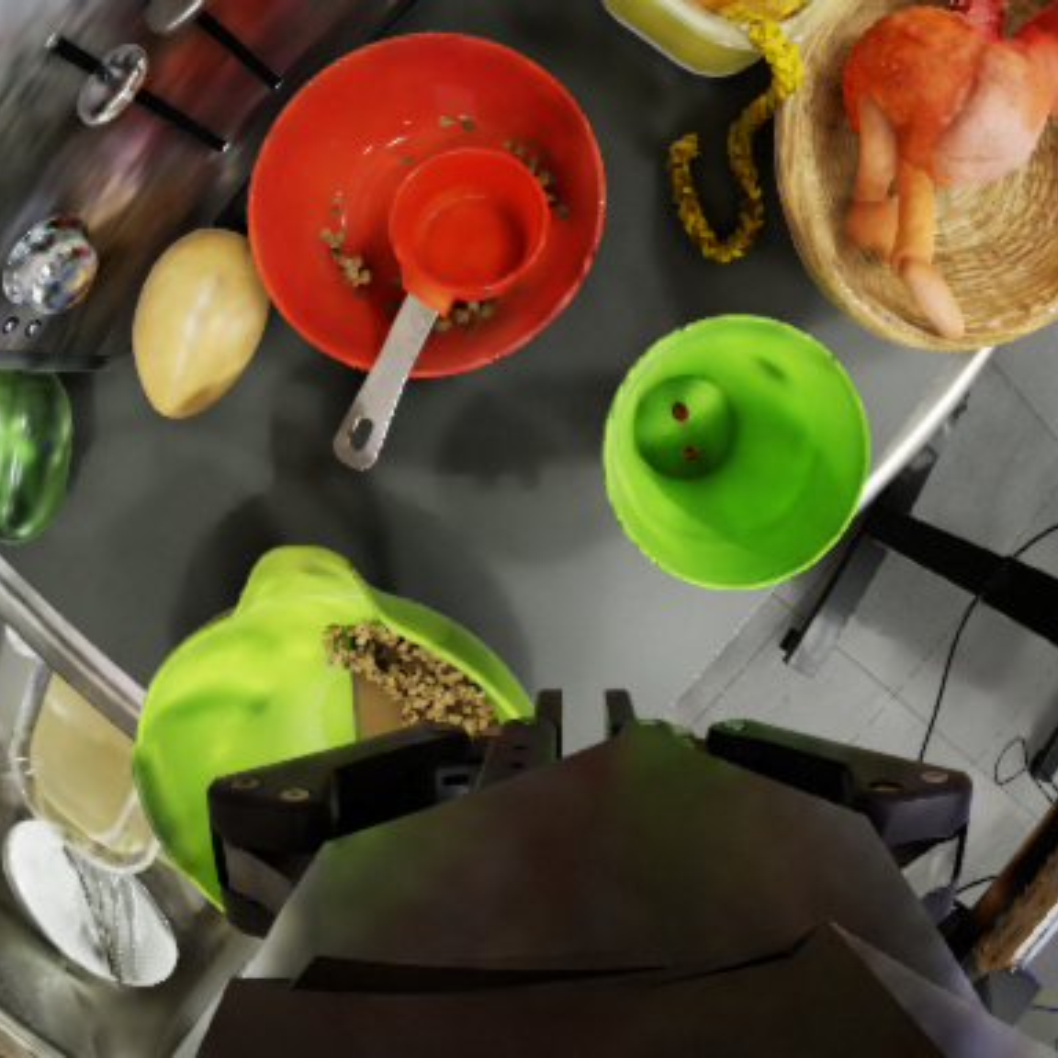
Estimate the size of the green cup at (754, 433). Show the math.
Real span ≈ 8.7 cm
Endpoints: (639, 549), (833, 355)
Span in pixels = √((833 - 639)² + (549 - 355)²) = 274 px
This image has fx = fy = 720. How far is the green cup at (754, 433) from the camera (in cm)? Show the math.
Depth = focal length · real span / span in pixels = 720 · 8.7 / 274 = 22.9 cm
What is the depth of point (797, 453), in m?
0.262
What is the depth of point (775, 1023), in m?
0.024
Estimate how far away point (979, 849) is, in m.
1.386
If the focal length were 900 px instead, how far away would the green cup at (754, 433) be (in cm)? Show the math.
Depth = focal length · real span / span in pixels = 900 · 8.7 / 274 = 28.6 cm
